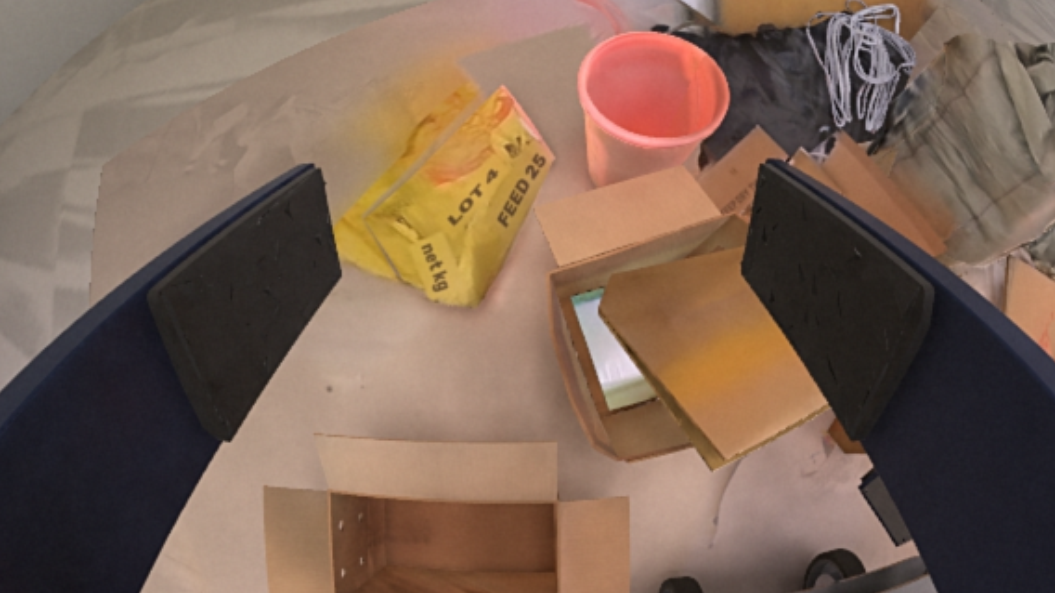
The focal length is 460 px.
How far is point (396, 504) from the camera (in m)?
0.753
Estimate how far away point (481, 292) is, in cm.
86.1
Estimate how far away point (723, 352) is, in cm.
41.4
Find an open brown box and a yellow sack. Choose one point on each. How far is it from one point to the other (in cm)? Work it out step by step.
Open brown box: pixel (446, 567), depth ≈ 71.1 cm
Yellow sack: pixel (465, 218), depth ≈ 89.8 cm
Gap in the image plane ≈ 64.3 cm
Depth gap = 89.8 − 71.1 = 18.7 cm
Distance = √(gap in the image plane² + depth gap²) = √(64.3² + 18.7²) = 67.0 cm
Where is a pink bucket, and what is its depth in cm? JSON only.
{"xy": [630, 110], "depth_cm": 92.7}
